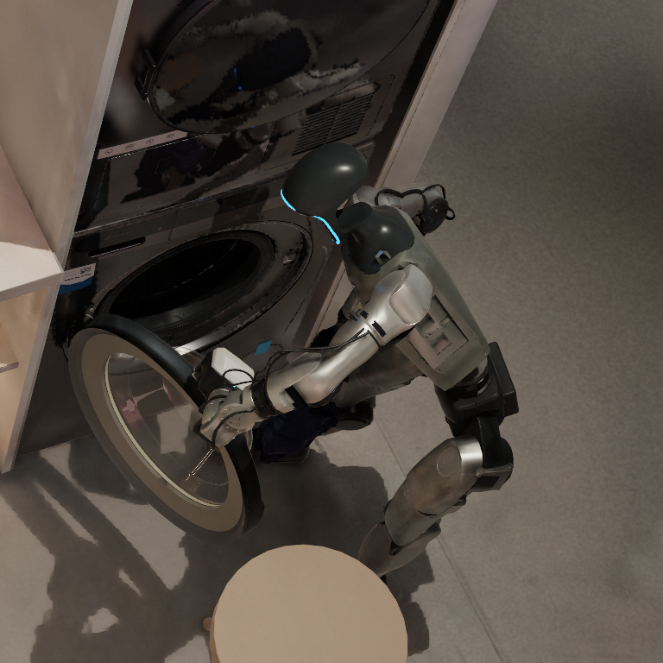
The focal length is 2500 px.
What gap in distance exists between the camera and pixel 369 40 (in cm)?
384.9

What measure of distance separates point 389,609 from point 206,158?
2.849 feet

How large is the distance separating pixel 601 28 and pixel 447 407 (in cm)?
168.1

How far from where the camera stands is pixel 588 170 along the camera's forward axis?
5.447 metres

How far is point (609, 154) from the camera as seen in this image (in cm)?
548.0

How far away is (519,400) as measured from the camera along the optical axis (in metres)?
5.129

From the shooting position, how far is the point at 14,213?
160.72 inches

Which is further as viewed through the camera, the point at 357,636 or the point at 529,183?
the point at 529,183

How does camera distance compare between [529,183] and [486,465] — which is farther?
[529,183]

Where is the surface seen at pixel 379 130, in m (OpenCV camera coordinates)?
(0.082, -0.343, 4.277)

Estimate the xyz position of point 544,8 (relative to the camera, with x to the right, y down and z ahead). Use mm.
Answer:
(479, -728, 5636)

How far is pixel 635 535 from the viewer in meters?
5.037

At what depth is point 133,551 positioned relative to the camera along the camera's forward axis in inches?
188.02

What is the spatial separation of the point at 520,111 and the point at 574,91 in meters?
0.145

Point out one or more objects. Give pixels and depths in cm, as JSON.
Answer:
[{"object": "washing machine panel", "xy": [110, 241], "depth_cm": 416.8}]

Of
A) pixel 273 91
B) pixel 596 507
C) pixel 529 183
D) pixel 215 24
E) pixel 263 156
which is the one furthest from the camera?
pixel 529 183

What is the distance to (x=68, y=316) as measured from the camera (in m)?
4.355

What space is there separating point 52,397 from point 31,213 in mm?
624
